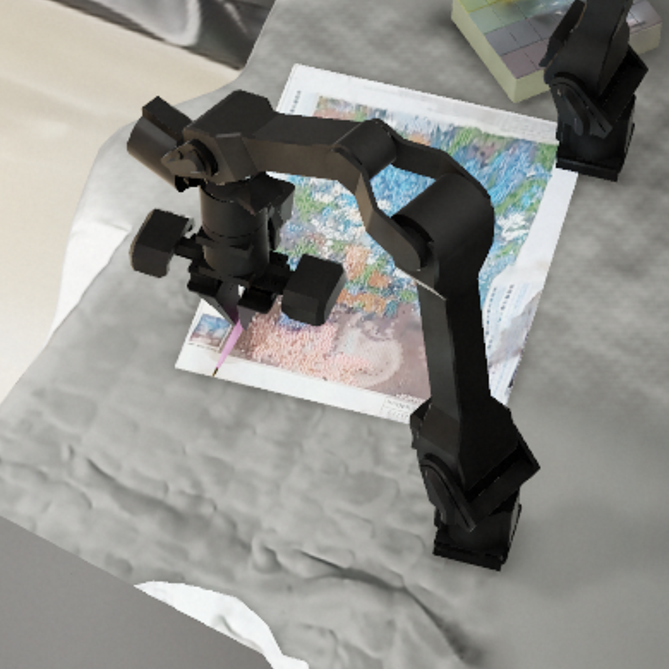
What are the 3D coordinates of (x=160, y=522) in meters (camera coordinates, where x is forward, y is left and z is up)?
(2.561, 0.154, -0.166)

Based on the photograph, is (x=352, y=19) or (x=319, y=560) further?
(x=352, y=19)

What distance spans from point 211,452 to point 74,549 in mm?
158

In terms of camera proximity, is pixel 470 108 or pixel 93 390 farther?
pixel 470 108

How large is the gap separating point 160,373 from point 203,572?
22.1 centimetres

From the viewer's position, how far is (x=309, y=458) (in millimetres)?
2604

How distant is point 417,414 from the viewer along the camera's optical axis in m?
2.434

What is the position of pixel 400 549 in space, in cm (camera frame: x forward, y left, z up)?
(253.9, -5.8, -18.8)

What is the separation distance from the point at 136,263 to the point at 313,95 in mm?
362

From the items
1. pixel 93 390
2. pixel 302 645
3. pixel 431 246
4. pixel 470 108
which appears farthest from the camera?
pixel 470 108

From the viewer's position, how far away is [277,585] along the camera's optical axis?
2520mm

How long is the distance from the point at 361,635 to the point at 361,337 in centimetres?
31.9

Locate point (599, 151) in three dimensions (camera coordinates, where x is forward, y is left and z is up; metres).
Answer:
(2.769, -0.252, 0.174)

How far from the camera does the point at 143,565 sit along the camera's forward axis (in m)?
2.536

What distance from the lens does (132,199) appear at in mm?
2782

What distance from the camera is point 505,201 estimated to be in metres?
2.777

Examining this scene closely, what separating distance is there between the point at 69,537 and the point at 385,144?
504 millimetres

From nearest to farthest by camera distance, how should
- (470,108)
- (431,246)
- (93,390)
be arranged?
(431,246) → (93,390) → (470,108)

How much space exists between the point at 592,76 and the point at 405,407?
1.157 ft

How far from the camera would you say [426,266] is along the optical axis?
225.5 cm

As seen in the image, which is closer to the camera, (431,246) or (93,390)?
(431,246)

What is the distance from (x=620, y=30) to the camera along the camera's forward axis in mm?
2672

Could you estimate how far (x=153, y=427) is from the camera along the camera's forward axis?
262.3 cm
